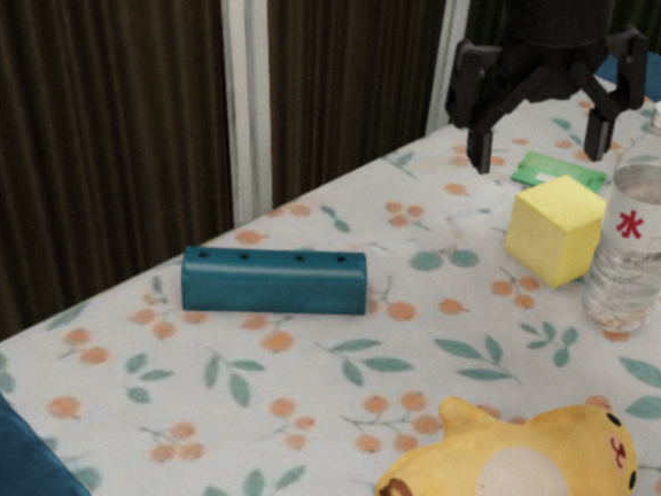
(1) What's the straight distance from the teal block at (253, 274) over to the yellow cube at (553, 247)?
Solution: 28.5 centimeters
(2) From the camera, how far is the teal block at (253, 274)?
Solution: 81.1 centimeters
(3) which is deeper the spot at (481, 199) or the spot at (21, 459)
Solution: The spot at (481, 199)
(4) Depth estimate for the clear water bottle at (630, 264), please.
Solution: 77.3 centimeters
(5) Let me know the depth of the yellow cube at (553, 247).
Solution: 85.3 centimeters
